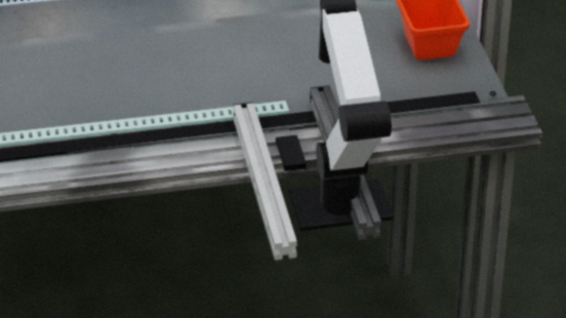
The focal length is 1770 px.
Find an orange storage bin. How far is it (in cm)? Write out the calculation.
Position in the image: (444, 16)
Edges: (404, 27), (468, 20)
Apparent size = sqrt((468 - 404)**2 + (27 - 20)**2) = 64 px
True size ~ 10.2 cm
Distance = focal length * true size / apparent size = 1770 * 10.2 / 64 = 282.1 cm
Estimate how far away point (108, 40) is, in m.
2.775
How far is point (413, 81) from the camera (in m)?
2.666
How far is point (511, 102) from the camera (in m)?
2.618
